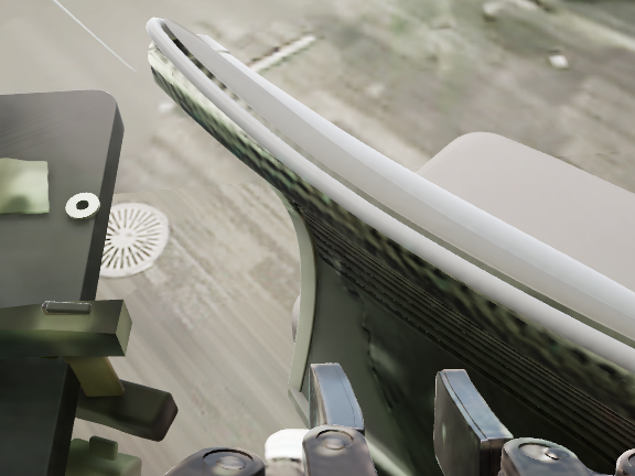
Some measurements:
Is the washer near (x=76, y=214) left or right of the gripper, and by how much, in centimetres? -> Left 14.3 centimetres.
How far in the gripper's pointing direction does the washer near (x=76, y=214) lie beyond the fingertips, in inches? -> 9.4 inches.
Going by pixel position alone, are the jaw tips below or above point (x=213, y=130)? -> Below.
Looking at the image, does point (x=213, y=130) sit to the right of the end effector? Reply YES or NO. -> NO.
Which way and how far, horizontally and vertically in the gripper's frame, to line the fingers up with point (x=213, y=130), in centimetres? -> Left 6.3 centimetres, up 5.8 centimetres.
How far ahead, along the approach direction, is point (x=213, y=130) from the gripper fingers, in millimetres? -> 225 millimetres.
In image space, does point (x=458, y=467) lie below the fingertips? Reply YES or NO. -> YES.
